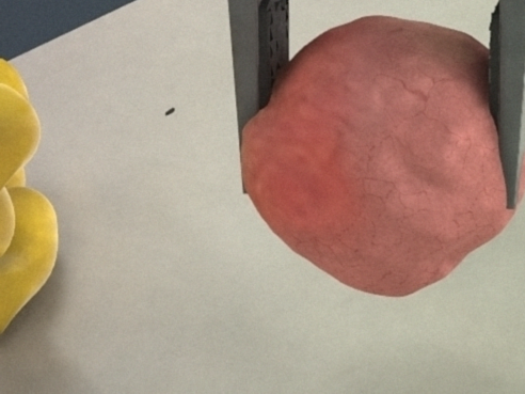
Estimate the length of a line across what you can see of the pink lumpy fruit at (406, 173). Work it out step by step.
Physical span ≈ 6.0 cm
Endpoints: (304, 46), (470, 252)
Span in pixels = √((470 - 304)² + (252 - 46)²) = 265 px
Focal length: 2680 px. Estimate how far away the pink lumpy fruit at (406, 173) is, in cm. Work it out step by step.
Depth = focal length × physical span / span in pixels = 2680 × 6.0 / 265 = 60.7 cm
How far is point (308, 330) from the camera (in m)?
0.662
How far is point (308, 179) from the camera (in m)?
0.593
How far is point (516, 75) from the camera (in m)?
0.593
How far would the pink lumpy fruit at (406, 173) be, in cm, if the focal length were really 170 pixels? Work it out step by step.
Depth = focal length × physical span / span in pixels = 170 × 6.0 / 265 = 3.8 cm
